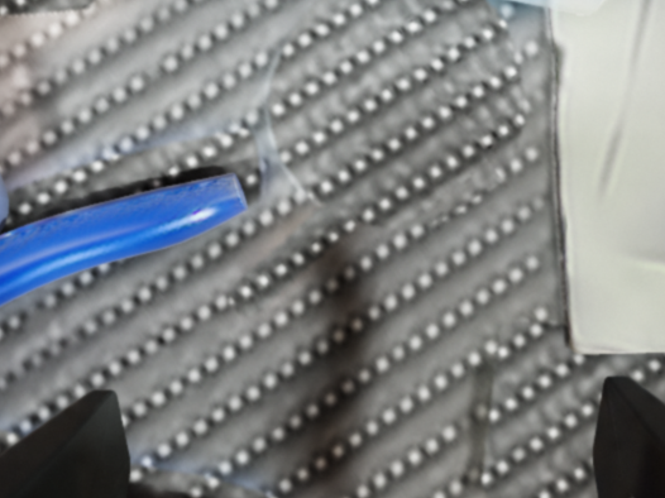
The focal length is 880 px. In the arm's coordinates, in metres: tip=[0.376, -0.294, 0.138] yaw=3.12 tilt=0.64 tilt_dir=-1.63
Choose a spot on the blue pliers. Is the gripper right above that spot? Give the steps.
Blue pliers: pixel (24, 268)
Spot straight below the gripper: (358, 385)
Error right in the image ≈ -0.063 m
Error up in the image ≈ 0.023 m
Image right, in the arm's axes = (cos(yaw), sin(yaw)) = (cos(3.12), sin(3.12)) = (-1.000, 0.022)
Image up, in the arm's axes = (-sin(yaw), cos(yaw)) = (-0.022, -1.000)
Move = error right × image right + error up × image up = -0.063 × (-1.000, 0.022) + 0.023 × (-0.022, -1.000) = (0.062, -0.024) m
Target = tip + move = (0.376, -0.294) + (0.062, -0.024) = (0.438, -0.318) m
Length of the move = √(0.062² + (-0.024)²) = 0.066 m
Lined up (within 0.02 m)? 0.066 ≥ 0.02, so no
